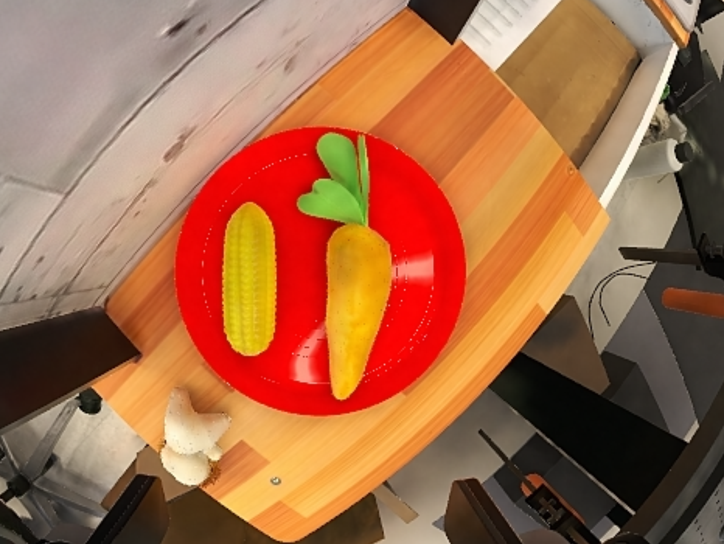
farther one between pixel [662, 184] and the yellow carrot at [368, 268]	pixel [662, 184]
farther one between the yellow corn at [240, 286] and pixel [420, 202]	pixel [420, 202]
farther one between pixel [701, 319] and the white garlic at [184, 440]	pixel [701, 319]
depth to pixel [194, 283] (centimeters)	21.8
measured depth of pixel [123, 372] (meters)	0.222
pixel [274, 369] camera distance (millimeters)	235
